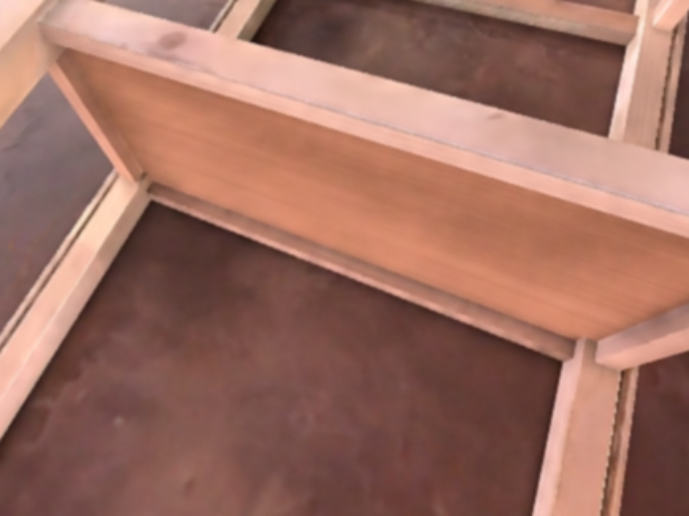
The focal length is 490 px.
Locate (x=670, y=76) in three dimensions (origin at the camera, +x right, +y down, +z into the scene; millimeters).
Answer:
(378, -229, 656)

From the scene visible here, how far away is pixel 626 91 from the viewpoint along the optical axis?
2.172 feet

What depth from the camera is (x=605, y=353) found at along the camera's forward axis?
1.665 feet

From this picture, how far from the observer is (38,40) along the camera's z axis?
1.072 feet

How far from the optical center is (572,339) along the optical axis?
0.548 m

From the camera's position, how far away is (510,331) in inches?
21.50

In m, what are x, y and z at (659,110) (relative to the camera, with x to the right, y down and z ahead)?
(0.353, -0.182, 0.636)

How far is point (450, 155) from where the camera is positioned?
308mm

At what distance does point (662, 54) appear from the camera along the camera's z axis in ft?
2.193

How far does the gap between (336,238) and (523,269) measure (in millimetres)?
180

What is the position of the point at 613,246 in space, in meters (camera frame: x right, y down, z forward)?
(0.171, -0.013, 0.371)

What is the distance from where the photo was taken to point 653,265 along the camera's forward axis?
0.377 m

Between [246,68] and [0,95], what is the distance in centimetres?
19.1

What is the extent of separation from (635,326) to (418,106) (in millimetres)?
291

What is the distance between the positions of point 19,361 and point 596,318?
55.8 centimetres

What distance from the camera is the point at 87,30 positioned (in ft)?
1.042

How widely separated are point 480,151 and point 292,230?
296 mm
